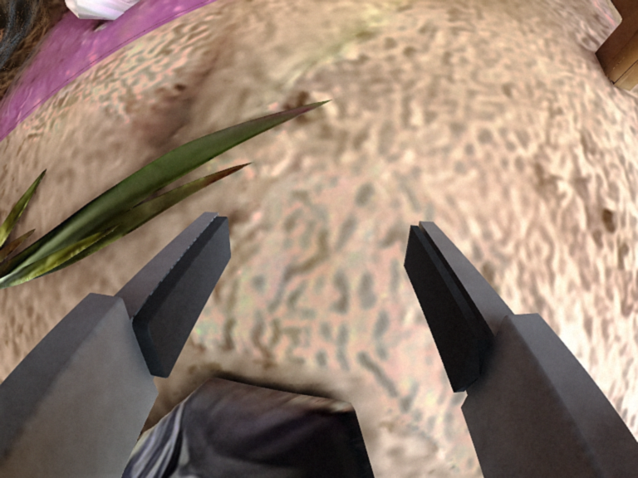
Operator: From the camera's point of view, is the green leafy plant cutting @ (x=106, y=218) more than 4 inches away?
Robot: yes
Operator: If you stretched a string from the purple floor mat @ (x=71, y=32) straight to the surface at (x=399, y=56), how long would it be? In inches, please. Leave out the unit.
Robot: 14.2
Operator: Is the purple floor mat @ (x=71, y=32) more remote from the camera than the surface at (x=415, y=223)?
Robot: yes
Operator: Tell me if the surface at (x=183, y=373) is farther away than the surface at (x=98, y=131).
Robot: no
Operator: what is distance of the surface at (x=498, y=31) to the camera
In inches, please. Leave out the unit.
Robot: 8.3
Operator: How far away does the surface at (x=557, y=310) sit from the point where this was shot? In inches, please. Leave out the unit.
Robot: 6.8
